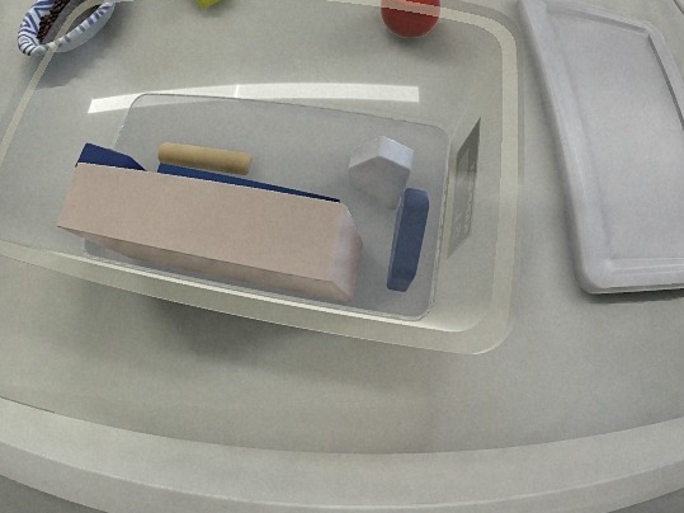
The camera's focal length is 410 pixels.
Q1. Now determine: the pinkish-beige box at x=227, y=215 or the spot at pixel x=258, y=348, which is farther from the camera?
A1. spot at pixel x=258, y=348

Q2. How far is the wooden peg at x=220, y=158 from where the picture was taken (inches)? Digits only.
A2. 11.8

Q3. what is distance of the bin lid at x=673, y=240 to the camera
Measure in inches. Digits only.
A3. 11.2

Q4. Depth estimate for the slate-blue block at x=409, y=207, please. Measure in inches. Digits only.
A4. 9.3

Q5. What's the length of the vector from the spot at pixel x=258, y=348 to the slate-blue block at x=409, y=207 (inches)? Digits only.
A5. 5.7

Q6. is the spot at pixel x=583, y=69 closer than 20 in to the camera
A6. yes

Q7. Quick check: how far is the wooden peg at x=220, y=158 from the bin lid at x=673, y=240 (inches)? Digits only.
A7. 15.8

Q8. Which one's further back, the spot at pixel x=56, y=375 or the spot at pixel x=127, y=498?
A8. spot at pixel x=56, y=375

